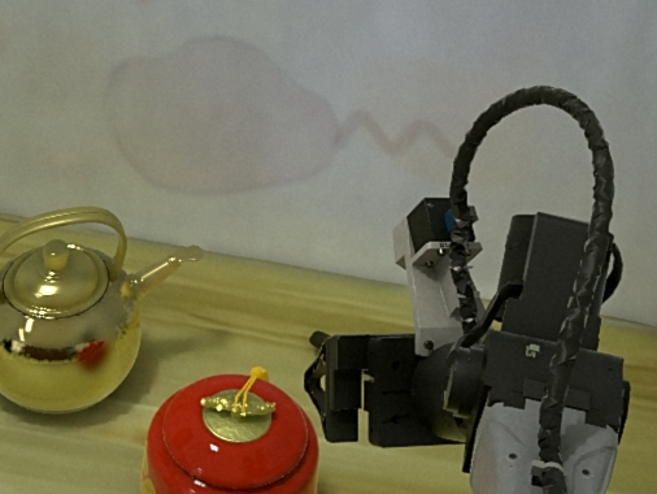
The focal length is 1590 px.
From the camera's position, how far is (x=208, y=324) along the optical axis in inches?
52.72

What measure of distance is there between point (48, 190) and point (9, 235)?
0.719 ft

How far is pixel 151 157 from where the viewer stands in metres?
1.337

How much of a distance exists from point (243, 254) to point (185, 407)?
0.987 feet

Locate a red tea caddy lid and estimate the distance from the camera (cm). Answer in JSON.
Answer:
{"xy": [243, 425], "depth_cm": 110.8}

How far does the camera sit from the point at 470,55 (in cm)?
124.0

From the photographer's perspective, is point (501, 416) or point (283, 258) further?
point (283, 258)

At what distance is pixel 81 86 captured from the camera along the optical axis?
4.240 ft

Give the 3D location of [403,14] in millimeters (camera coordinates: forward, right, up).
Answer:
(1222, 57, 178)

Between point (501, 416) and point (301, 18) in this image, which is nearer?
point (501, 416)

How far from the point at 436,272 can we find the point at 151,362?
406 millimetres

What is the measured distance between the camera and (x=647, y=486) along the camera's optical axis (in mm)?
1270

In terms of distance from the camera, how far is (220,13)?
1227 mm

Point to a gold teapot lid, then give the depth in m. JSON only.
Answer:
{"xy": [38, 287], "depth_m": 1.191}

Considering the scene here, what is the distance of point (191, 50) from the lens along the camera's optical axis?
4.110ft

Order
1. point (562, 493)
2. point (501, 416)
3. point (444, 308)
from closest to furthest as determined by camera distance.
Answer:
point (562, 493) < point (501, 416) < point (444, 308)

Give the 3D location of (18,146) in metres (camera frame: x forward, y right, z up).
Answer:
(1.349, -0.265, 0.086)

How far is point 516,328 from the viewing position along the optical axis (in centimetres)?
84.1

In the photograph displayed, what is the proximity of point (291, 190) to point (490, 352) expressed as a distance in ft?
1.916
